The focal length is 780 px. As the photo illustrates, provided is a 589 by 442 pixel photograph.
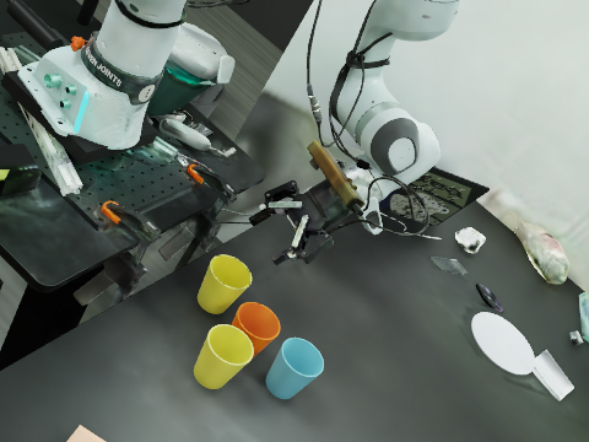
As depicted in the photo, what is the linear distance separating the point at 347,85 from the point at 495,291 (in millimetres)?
808

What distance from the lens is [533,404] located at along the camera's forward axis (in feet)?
5.320

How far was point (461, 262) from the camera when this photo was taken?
6.223 ft

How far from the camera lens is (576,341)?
1867mm

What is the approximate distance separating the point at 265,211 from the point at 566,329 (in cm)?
95.7

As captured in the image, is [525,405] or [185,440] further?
[525,405]

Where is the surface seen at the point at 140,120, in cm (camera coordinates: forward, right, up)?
(130.4, -25.5, 16.6)

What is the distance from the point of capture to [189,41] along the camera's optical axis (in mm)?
1431

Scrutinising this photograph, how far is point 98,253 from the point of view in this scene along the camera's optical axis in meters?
1.192

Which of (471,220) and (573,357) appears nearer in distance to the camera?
(573,357)

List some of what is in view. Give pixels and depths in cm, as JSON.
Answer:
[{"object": "yellow cup", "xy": [237, 275], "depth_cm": 136.9}, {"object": "blue cup", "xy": [286, 377], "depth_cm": 125.1}, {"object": "white oval disc", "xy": [513, 343], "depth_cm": 174.4}]

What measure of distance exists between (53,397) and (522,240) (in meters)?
1.420

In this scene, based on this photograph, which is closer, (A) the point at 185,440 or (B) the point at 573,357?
(A) the point at 185,440

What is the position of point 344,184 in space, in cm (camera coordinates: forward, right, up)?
(123.5, 7.9, 5.7)

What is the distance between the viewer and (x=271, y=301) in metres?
1.456

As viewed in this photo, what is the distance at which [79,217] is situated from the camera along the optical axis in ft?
4.024

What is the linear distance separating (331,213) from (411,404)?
16.03 inches

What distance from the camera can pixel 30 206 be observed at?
3.914ft
